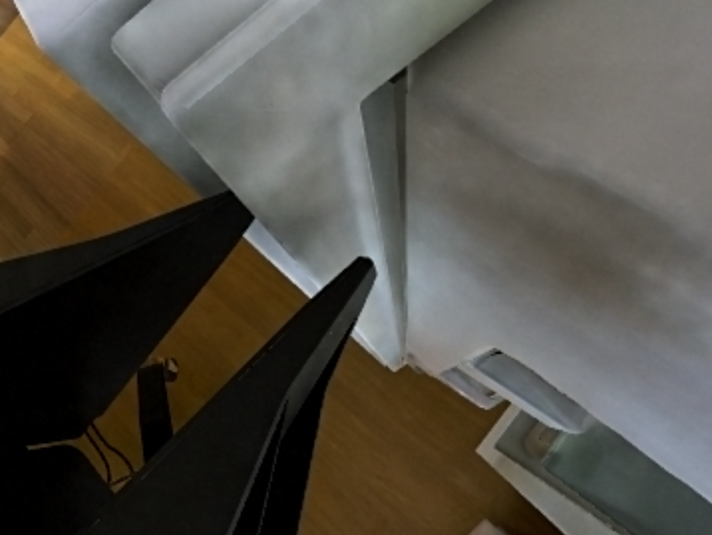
[request] Looking at this photo, what's the depth of point 207,289? Answer in a sentence.
[reply] Point 207,289 sits about 1260 mm away.
[request] Based on this photo, what's the distance between point 18,261 and point 225,154? Answer in a sentence.
[reply] That's roughly 43 mm.
[request] Give the depth of point 162,152 relative to the camera. Answer in a sentence.
[reply] It's roughly 83 mm from the lens.
[request] i need the depth for point 424,189
Tell me briefly.
[reply] Close to 115 mm.
[request] Say which is more distant from the camera: point 191,376 or point 18,261. Answer in a sentence.
[reply] Point 191,376 is deeper.
[request] What's the 3D distance point 207,289 to point 162,152? Tell me briefly.
[reply] ~1257 mm
